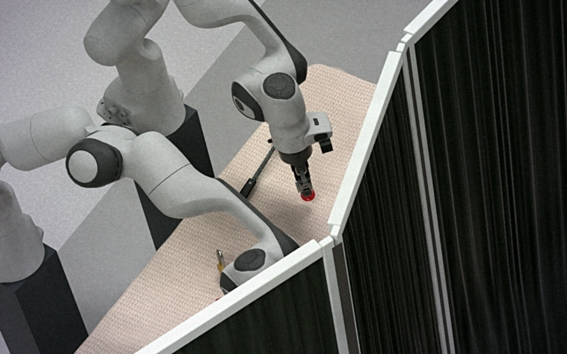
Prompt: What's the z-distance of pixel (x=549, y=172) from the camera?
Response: Roughly 4.18 meters.

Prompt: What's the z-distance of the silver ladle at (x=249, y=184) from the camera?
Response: Roughly 4.46 meters.

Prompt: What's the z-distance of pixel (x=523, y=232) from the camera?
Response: Roughly 4.20 meters.

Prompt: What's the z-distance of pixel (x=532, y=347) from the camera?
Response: Roughly 4.55 meters.

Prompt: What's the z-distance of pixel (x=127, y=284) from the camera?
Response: Roughly 5.31 meters.

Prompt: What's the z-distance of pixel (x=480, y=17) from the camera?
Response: Roughly 3.60 meters.

